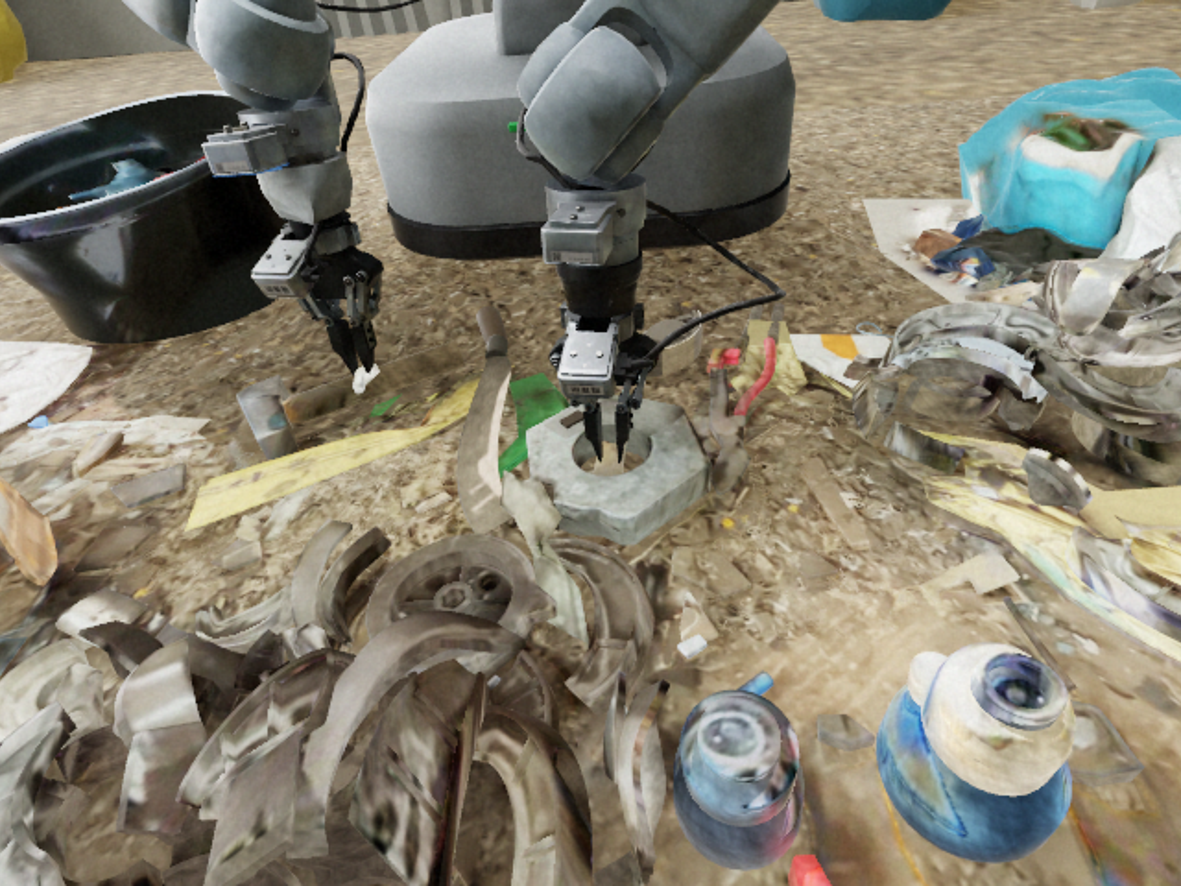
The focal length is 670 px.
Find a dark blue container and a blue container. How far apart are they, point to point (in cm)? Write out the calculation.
Dark blue container: at (740, 761), depth ≈ 34.3 cm
Blue container: at (993, 720), depth ≈ 34.7 cm
Offset in the image plane ≈ 13.2 cm
Depth offset = 34.7 - 34.3 = 0.4 cm
Total distance = sqrt(offset in the image plane^2 + depth offset^2) = sqrt(13.2^2 + 0.4^2) = 13.2 cm
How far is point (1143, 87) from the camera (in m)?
0.98
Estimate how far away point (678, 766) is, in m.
0.40
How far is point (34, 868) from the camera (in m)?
0.39
